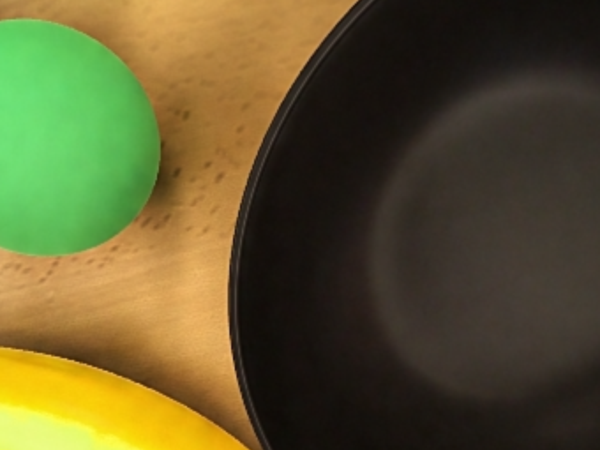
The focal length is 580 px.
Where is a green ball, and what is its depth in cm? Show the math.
Pixel: (23, 161)
Edges: (35, 19), (35, 255)
Size in the image = 255 - 19 = 236 px
Actual size ≈ 5.6 cm
Distance = focal length · actual size / size in the image = 580 · 5.6 / 236 = 13.8 cm
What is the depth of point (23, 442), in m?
0.172
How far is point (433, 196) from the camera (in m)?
0.180
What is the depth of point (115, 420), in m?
0.173
